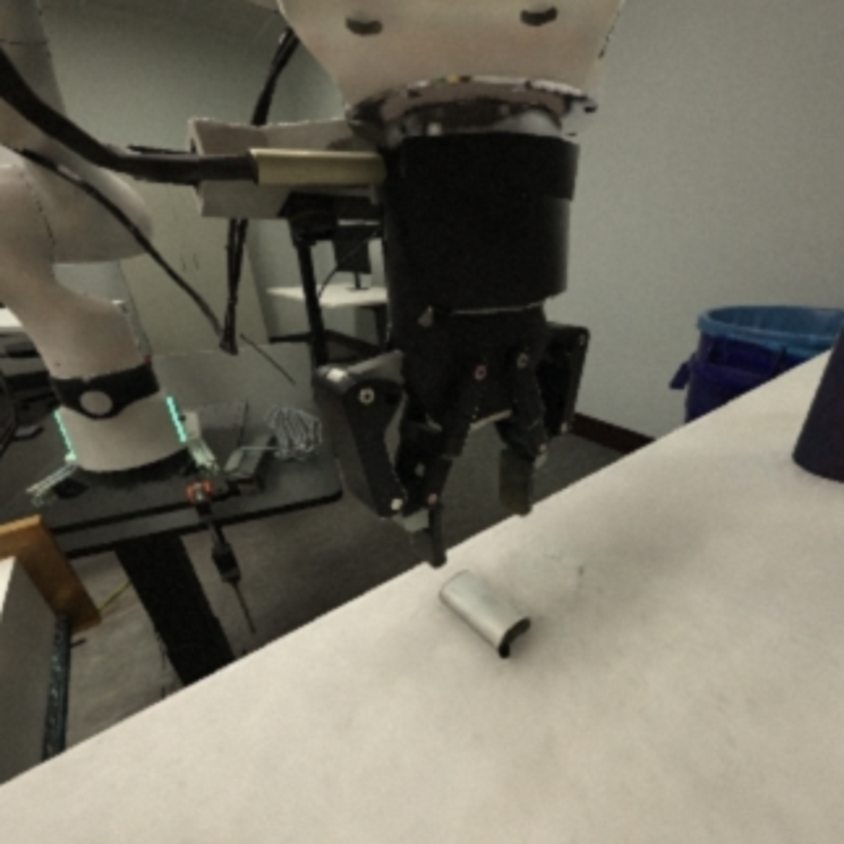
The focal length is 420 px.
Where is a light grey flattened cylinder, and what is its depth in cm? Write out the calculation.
Pixel: (500, 623)
Edge pixels: (451, 577), (516, 639)
Size in pixels = √((516 − 451)² + (639 − 577)²) = 90 px
True size ≈ 5.3 cm
Distance from the camera = focal length × true size ÷ size in pixels = 420 × 5.3 ÷ 90 = 24.7 cm
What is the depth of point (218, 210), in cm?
17.6
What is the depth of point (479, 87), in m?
0.112
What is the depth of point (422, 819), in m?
0.168
